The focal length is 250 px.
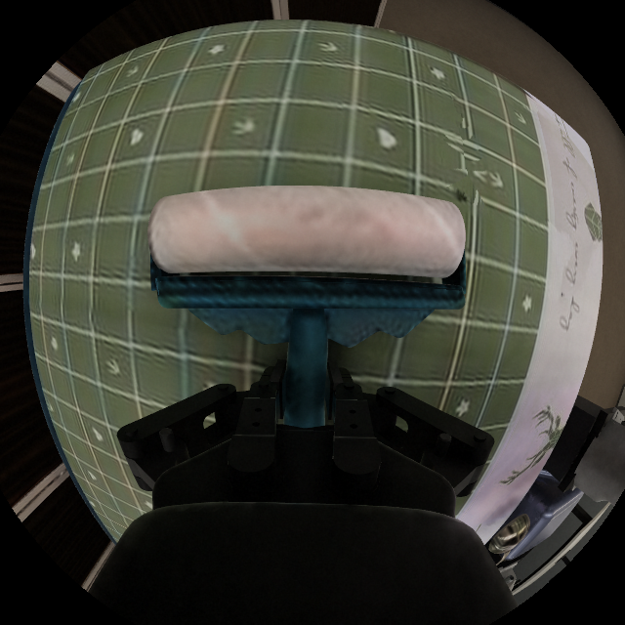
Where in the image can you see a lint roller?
[259,213]

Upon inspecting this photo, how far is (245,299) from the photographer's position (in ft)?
0.374

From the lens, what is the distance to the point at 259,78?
0.127 metres

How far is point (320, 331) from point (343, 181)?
9.7cm

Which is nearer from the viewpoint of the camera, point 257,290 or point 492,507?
point 257,290

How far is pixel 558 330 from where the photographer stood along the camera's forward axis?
16.1 cm

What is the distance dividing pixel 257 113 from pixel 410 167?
115mm

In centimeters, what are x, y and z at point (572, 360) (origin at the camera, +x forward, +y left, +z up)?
(16.8, -30.1, -5.6)

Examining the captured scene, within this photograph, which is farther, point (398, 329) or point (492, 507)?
point (492, 507)

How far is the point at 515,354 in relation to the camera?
0.163 m

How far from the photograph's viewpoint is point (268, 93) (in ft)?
0.426

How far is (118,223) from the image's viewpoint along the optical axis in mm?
142

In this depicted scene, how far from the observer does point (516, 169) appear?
0.455 ft

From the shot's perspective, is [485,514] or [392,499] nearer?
[392,499]

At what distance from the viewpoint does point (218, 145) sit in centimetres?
13.6

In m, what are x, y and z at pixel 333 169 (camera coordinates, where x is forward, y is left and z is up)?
(0.141, -0.014, 0.092)

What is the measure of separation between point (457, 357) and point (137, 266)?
247 mm

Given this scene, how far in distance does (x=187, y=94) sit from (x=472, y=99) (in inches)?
9.67
